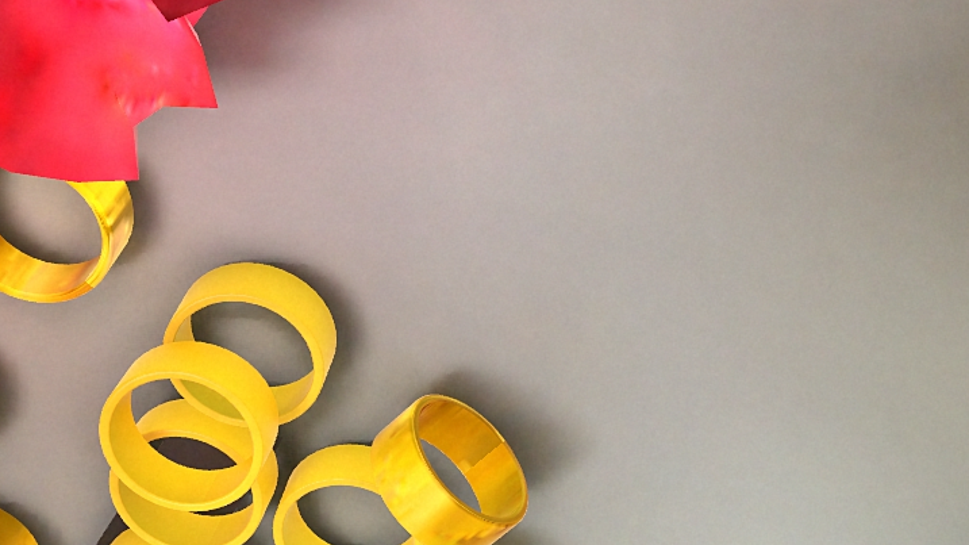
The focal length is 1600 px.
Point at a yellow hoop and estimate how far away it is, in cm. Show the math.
Position in the image: (408, 464)
Endpoints: (399, 415), (498, 539)
Size in the image = √((498 - 399)² + (539 - 415)²) = 159 px
Physical size ≈ 2.4 cm
Distance = focal length × physical size / size in the image = 1600 × 2.4 / 159 = 24.2 cm
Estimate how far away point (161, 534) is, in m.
0.26
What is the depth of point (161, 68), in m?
0.20
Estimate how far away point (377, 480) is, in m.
0.24
